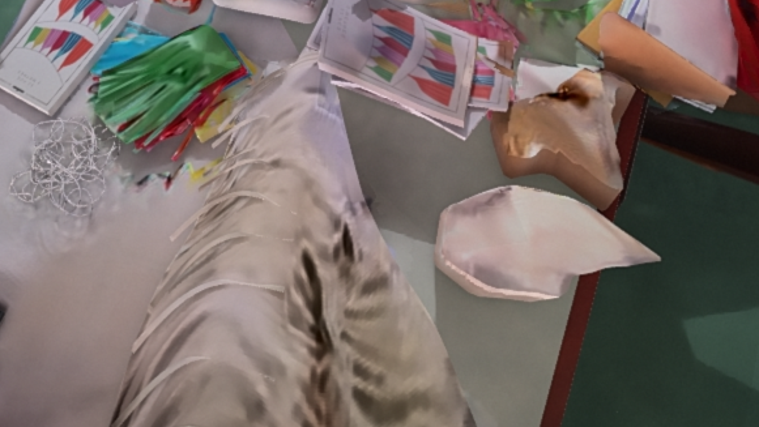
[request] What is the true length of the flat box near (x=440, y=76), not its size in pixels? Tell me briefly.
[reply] Somewhere around 0.25m.
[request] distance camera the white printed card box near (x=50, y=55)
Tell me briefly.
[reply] Maybe 1.54m.
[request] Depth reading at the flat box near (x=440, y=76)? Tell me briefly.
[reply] Roughly 1.34m from the viewpoint.
